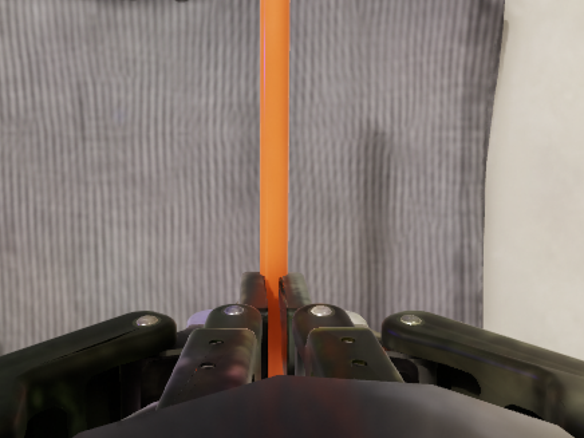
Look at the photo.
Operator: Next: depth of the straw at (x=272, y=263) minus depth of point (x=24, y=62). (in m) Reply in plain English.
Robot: Just about -0.057 metres.
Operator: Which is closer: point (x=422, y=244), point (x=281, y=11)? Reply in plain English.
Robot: Point (x=281, y=11) is the nearer one.
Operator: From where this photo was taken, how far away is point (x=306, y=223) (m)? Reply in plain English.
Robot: About 0.247 metres.
